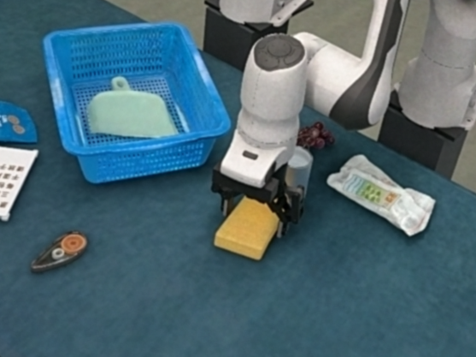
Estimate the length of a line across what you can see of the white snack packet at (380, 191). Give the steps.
Real size ≈ 17.8 cm
Endpoints: (341, 167), (428, 221)
Size in the image = √((428 − 341)² + (221 − 167)²) = 102 px
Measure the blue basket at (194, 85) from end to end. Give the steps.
Real size ≈ 26.5 cm
Endpoints: (55, 111), (213, 83)
Size in the image = √((213 − 55)² + (111 − 83)²) = 160 px
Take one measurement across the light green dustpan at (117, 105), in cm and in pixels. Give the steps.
Real size ≈ 14.1 cm
Endpoints: (88, 103), (167, 109)
Size in the image = √((167 − 88)² + (109 − 103)²) = 79 px
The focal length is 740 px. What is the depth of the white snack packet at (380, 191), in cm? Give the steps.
Depth = focal length × real size / size in the image = 740 × 17.8 / 102 = 129.1 cm
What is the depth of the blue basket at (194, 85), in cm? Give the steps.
Depth = focal length × real size / size in the image = 740 × 26.5 / 160 = 122.6 cm
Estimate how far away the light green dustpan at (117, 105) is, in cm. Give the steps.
Depth = focal length × real size / size in the image = 740 × 14.1 / 79 = 132.1 cm
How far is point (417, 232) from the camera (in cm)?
120.4
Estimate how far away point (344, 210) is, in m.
1.254
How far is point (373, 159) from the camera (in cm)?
137.2
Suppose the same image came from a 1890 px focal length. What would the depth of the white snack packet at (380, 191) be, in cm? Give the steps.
Depth = focal length × real size / size in the image = 1890 × 17.8 / 102 = 329.8 cm
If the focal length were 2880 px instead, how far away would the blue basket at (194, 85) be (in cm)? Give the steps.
Depth = focal length × real size / size in the image = 2880 × 26.5 / 160 = 477.0 cm
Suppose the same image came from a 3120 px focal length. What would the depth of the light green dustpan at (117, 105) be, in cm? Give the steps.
Depth = focal length × real size / size in the image = 3120 × 14.1 / 79 = 556.9 cm
